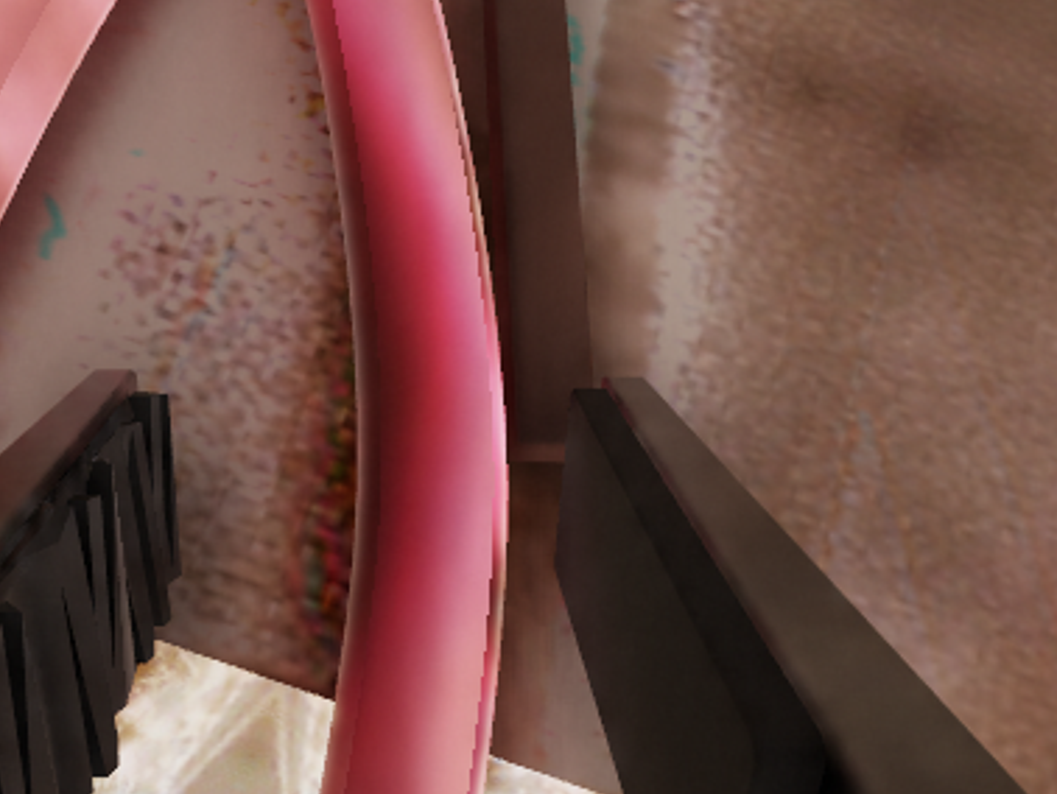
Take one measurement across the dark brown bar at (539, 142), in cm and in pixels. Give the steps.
Physical span ≈ 1.0 cm
Edge pixels: (489, 146), (575, 140)
Span in pixels = √((575 − 489)² + (146 − 140)²) = 86 px
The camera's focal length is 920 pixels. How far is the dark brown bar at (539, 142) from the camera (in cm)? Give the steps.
Distance from the camera = focal length × physical span ÷ span in pixels = 920 × 1.0 ÷ 86 = 10.7 cm
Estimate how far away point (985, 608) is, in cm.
10.7
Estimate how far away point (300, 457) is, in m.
0.107
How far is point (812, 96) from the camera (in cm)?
12.3
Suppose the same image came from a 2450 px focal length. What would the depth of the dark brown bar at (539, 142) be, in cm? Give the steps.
Distance from the camera = focal length × physical span ÷ span in pixels = 2450 × 1.0 ÷ 86 = 28.5 cm
